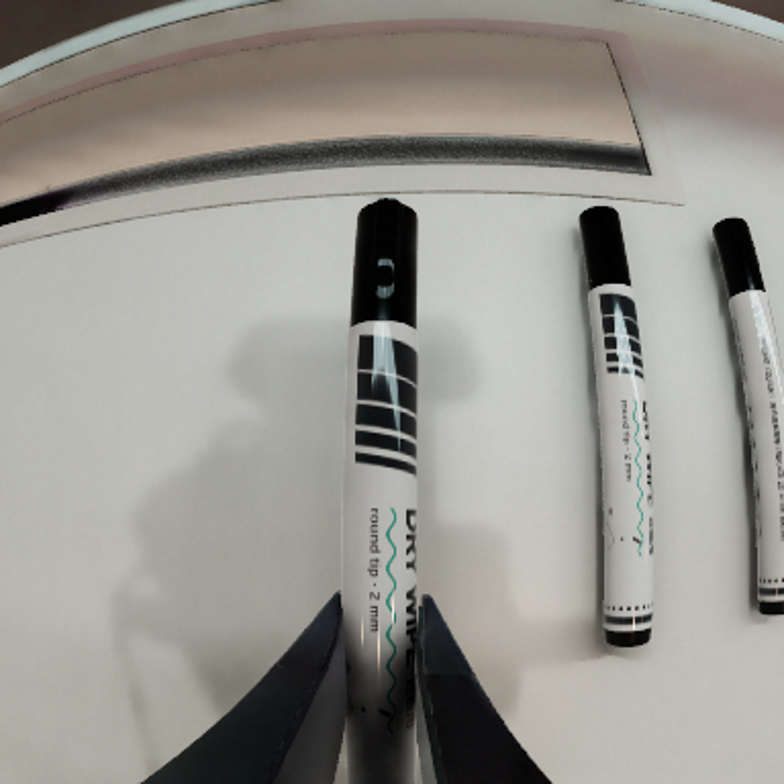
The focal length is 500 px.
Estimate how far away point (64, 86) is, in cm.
21.0
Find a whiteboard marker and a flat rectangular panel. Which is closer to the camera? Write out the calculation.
Whiteboard marker: pixel (366, 621), depth ≈ 8.8 cm
Flat rectangular panel: pixel (205, 121), depth ≈ 19.2 cm
Comparison: 8.8 < 19.2
Closer: whiteboard marker
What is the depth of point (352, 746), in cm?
8.3
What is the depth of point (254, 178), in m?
0.18
